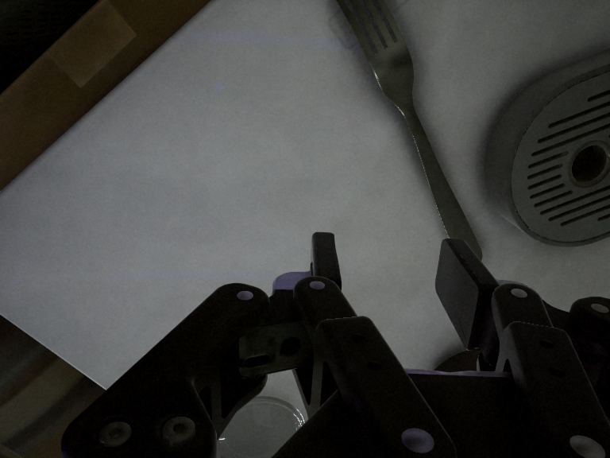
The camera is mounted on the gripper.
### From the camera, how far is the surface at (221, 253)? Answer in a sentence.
The camera is separated from the surface at (221, 253) by 30.5 cm.

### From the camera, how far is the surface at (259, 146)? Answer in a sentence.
The camera is separated from the surface at (259, 146) by 28.2 cm.

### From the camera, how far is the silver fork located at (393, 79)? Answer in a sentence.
The camera is separated from the silver fork located at (393, 79) by 26.0 cm.

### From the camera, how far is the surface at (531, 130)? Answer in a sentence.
The camera is separated from the surface at (531, 130) by 27.1 cm.

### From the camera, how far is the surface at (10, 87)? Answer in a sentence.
The camera is separated from the surface at (10, 87) by 28.9 cm.

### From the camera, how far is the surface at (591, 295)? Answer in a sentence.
The camera is separated from the surface at (591, 295) by 36.3 cm.

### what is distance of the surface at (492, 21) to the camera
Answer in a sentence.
The depth at the surface at (492, 21) is 27.3 cm.

